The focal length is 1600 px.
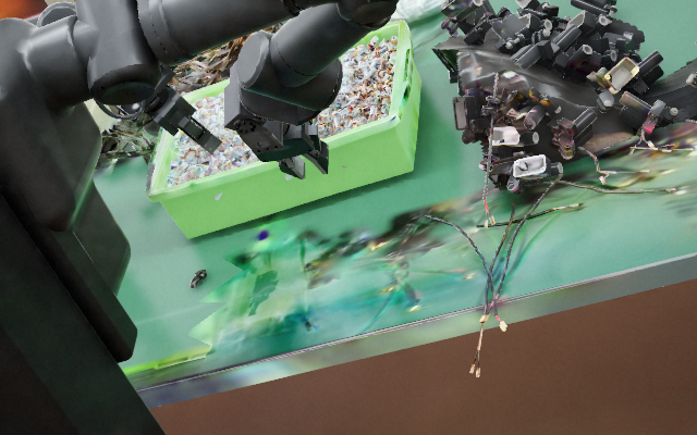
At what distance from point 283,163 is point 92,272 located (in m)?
0.42

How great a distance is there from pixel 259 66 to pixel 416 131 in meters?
0.54

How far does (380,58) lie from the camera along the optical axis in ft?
8.23

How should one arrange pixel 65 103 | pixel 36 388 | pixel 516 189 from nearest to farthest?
pixel 36 388 < pixel 65 103 < pixel 516 189

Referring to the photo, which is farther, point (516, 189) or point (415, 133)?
point (415, 133)

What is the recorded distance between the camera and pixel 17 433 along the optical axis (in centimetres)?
180.8

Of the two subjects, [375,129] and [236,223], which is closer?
[375,129]

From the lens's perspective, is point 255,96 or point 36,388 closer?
point 36,388

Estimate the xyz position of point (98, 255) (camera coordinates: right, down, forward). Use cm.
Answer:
(-30.7, 4.6, 196.0)

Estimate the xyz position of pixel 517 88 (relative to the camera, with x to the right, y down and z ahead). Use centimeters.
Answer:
(23.9, -18.2, 224.9)

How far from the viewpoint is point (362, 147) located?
2.37 meters

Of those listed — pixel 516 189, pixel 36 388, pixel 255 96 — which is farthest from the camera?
pixel 516 189

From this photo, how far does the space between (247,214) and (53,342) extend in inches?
27.14

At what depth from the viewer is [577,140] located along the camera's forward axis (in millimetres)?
2202

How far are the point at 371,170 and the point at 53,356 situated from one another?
2.393ft

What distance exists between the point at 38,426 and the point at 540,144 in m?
0.84

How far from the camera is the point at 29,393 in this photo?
177.0 centimetres

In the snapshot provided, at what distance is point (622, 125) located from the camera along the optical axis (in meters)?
2.25

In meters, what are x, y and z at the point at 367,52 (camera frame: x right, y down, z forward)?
(0.031, -0.264, 2.555)

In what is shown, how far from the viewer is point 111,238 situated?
79.05 inches

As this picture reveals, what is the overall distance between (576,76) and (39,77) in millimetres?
812

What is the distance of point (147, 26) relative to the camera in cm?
181.5

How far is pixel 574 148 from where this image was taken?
7.239ft
